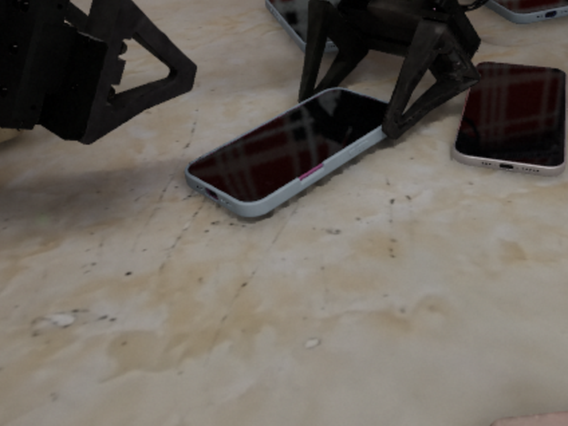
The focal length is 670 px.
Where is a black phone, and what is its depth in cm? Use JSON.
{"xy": [512, 106], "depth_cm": 48.9}
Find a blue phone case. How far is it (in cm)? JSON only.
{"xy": [527, 16], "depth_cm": 64.4}
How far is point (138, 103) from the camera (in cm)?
32.6
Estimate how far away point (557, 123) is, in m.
0.465
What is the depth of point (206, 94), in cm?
54.5
